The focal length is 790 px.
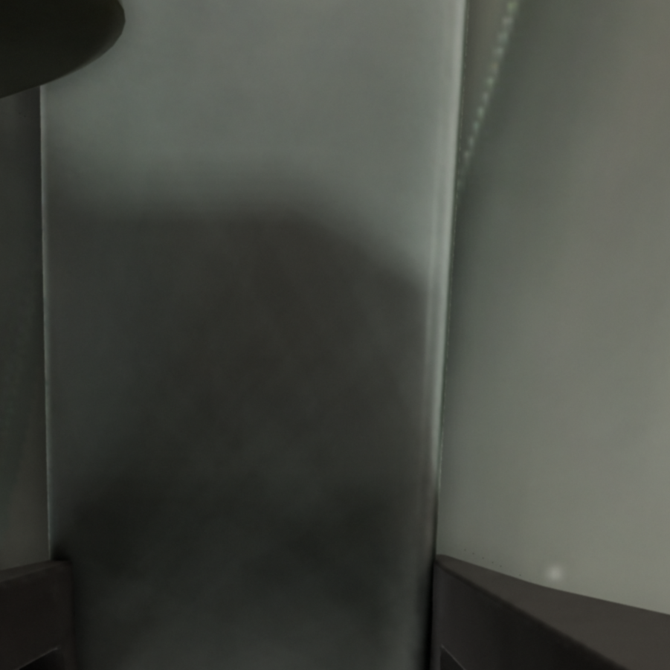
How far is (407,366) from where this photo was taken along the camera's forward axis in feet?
0.318

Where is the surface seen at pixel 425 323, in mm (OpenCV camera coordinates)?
(11, -1, 96)

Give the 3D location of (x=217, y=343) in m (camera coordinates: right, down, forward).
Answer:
(-0.014, 0.001, 0.096)

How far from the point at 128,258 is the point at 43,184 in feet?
0.043

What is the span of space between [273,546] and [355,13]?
0.215ft

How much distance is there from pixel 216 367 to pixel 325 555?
0.092 ft

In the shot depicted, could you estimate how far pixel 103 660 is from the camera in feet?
0.337

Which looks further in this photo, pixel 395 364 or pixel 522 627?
pixel 395 364

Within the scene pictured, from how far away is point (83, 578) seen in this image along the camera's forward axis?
101mm

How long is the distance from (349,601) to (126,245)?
5.3cm

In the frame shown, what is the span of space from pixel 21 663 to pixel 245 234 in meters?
0.054

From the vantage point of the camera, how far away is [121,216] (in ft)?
0.306

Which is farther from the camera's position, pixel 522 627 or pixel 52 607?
pixel 52 607

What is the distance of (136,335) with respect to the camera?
0.096m

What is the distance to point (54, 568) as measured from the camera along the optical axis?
0.308ft

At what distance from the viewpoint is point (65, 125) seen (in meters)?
0.092

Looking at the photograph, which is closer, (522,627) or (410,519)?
(522,627)

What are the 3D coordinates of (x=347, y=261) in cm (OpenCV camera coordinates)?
(0.2, -0.9, 9.5)

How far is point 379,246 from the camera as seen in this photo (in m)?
0.094

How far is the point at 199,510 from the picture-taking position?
0.326ft

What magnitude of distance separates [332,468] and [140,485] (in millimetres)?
24
